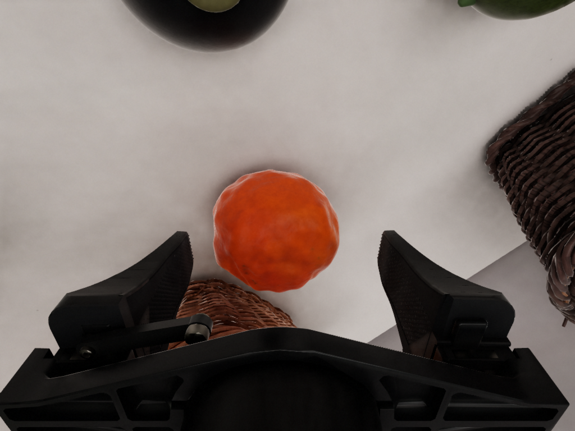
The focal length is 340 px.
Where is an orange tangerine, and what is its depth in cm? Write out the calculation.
Pixel: (292, 226)
Edges: (214, 231), (339, 231)
Size in the image = 339 - 214 = 125 px
True size ≈ 6.8 cm
Depth = focal length · true size / size in the image = 340 · 6.8 / 125 = 18.5 cm
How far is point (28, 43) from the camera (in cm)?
13.7
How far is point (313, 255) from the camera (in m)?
0.178
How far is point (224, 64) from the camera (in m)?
0.163
